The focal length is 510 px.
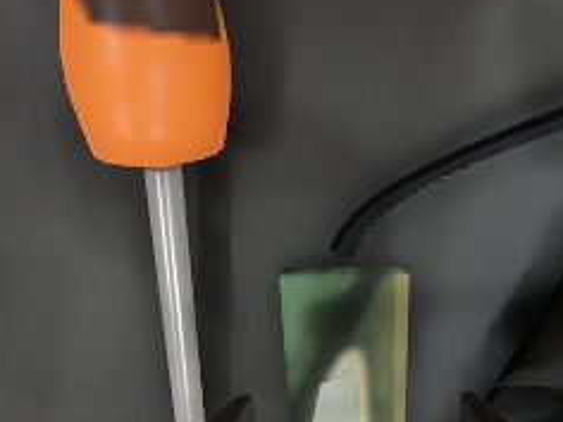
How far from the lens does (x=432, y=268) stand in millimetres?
119

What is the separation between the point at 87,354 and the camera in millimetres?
140

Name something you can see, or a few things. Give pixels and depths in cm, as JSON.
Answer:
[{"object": "orange screwdriver", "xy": [156, 44], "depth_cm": 8.4}]

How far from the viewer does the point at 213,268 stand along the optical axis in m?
0.126

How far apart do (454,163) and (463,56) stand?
0.073 feet

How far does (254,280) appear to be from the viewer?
0.126 meters

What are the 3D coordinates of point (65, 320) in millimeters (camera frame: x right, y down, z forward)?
(-52, 27, 137)

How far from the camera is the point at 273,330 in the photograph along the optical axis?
131mm

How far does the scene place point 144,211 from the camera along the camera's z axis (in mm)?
123

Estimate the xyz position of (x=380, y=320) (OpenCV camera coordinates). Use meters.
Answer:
(0.024, 0.026, 0.121)

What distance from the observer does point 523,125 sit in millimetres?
96

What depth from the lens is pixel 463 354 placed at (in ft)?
0.414

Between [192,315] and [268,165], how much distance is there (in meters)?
0.037

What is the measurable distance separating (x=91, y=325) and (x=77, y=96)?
6.7 centimetres

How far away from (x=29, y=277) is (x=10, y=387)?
35 millimetres
